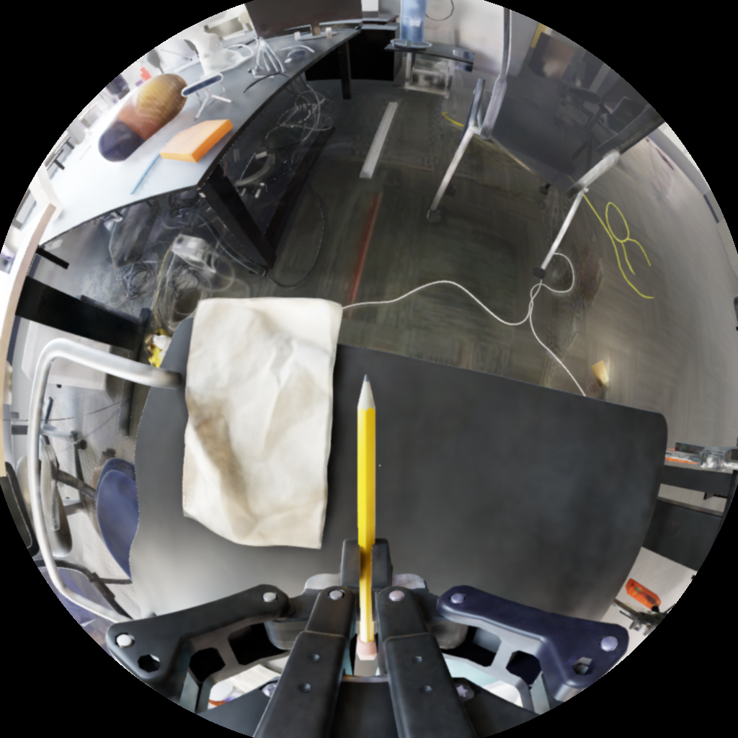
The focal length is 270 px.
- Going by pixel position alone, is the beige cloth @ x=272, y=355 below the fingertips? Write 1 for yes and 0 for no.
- 0.
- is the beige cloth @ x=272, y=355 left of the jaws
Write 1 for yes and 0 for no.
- 1
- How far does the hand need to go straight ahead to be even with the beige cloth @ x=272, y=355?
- About 4.6 cm, forward only.
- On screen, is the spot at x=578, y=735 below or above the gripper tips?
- In the shot, the spot at x=578, y=735 is below the gripper tips.
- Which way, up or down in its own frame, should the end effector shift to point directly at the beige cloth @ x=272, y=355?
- You'd move up.
